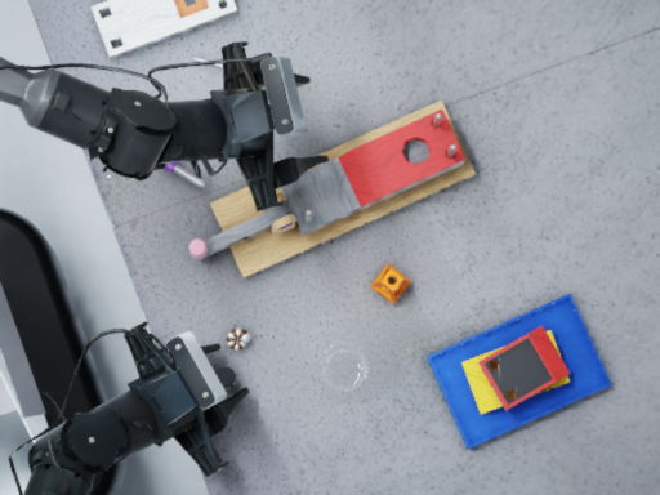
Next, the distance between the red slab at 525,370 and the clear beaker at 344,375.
Looks like 18 cm.
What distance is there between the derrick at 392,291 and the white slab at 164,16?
I'd say 37 cm.
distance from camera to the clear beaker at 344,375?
Roughly 238 cm from the viewpoint.
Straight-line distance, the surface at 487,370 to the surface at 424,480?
It comes to 13 cm.
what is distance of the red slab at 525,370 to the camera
Roughly 238 cm from the viewpoint.
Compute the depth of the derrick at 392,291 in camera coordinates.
The depth is 239 cm.
